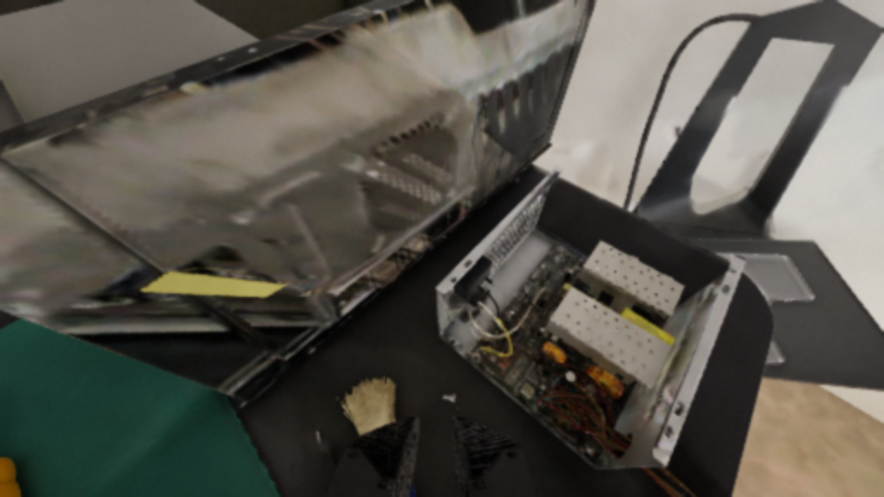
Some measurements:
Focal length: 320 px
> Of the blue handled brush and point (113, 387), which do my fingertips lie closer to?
The blue handled brush
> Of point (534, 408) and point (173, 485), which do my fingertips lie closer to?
Point (534, 408)
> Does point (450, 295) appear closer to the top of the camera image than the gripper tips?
Yes
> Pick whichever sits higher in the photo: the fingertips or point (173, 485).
The fingertips
